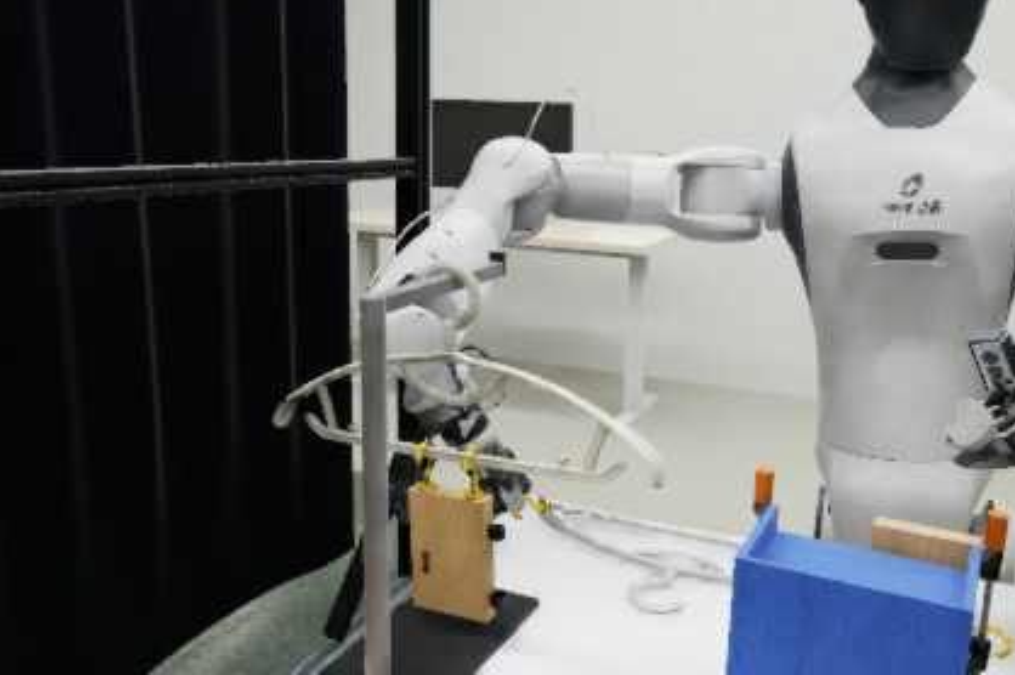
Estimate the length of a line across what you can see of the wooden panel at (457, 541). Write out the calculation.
Actual span ≈ 12.8 cm
Endpoints: (455, 488), (460, 616)
Span in the image = √((460 - 455)² + (616 - 488)²) = 128 px
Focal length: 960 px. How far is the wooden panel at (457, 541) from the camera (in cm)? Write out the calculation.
Depth = focal length · actual span / span in the image = 960 · 12.8 / 128 = 96.0 cm
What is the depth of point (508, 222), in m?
1.201
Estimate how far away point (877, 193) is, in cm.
112.6
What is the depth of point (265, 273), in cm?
213.0
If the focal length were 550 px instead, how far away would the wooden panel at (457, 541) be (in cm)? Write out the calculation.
Depth = focal length · actual span / span in the image = 550 · 12.8 / 128 = 55.0 cm
